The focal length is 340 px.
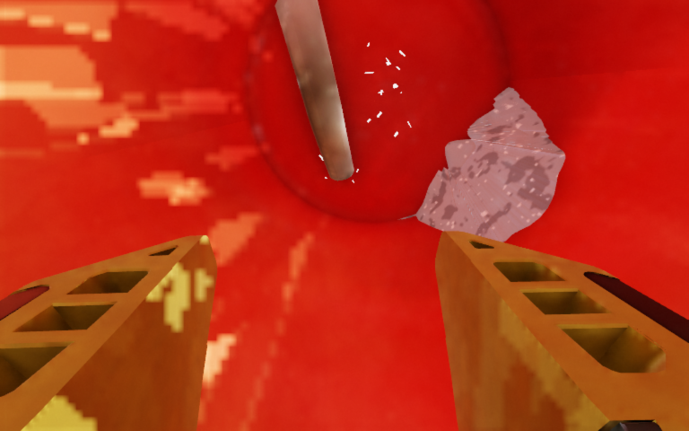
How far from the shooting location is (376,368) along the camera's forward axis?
0.606 feet

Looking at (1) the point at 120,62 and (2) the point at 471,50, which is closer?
(1) the point at 120,62

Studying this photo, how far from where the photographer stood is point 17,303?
0.192 ft

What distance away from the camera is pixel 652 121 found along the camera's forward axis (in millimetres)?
164

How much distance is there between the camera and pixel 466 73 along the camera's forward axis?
273mm

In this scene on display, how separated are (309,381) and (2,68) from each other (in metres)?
0.18

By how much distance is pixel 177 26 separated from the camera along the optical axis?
0.627 feet

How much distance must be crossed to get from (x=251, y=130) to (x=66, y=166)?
6.50 inches

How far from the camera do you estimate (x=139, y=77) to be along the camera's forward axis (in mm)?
176

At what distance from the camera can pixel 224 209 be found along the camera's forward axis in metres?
0.23

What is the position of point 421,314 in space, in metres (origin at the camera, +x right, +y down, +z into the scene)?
(0.048, 0.062, 0.215)

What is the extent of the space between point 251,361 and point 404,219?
189 mm

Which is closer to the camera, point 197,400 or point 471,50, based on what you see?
point 197,400

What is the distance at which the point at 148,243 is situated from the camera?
0.556 feet

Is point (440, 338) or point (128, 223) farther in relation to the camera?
point (440, 338)

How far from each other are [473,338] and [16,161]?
0.526 ft

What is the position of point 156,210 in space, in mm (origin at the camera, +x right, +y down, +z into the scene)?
(-99, -3, 181)

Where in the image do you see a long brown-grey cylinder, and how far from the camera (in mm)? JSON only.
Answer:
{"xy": [326, 93], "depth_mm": 256}
